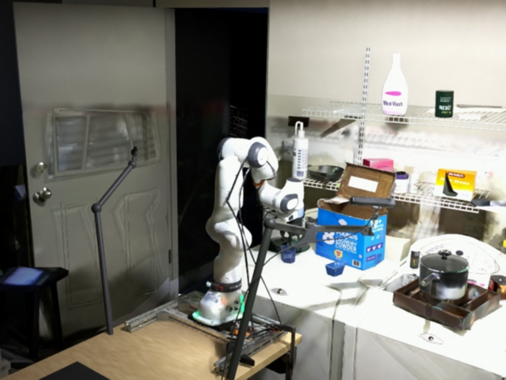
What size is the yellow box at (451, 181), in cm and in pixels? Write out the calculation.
Actual span ~ 17.5 cm
Edges: (436, 179), (474, 186)
Apparent span = sqrt((474 - 436)**2 + (186 - 179)**2) = 39 px
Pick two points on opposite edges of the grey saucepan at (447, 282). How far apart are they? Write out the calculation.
Actual span ~ 18.0 cm
Edges: (419, 279), (467, 285)
Apparent span = sqrt((467 - 419)**2 + (285 - 279)**2) = 48 px
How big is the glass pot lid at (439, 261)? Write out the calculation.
Actual span ~ 19.0 cm
Edges: (419, 261), (468, 261)
Apparent span = 468 - 419 = 49 px
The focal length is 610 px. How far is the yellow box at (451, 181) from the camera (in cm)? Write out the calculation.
Distance = focal length * actual span / apparent span = 610 * 17.5 / 39 = 273.7 cm
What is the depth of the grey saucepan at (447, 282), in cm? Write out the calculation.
Distance = focal length * actual span / apparent span = 610 * 18.0 / 48 = 228.8 cm
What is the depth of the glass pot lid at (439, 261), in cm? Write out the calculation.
Distance = focal length * actual span / apparent span = 610 * 19.0 / 49 = 236.5 cm
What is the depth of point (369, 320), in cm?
244.3
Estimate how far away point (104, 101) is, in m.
3.781
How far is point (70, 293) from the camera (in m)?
3.955
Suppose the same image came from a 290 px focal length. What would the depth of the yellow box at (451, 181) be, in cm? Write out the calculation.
Distance = focal length * actual span / apparent span = 290 * 17.5 / 39 = 130.1 cm
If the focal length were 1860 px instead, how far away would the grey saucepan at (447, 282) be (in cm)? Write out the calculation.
Distance = focal length * actual span / apparent span = 1860 * 18.0 / 48 = 697.5 cm
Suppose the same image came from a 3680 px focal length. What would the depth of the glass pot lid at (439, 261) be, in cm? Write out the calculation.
Distance = focal length * actual span / apparent span = 3680 * 19.0 / 49 = 1426.9 cm
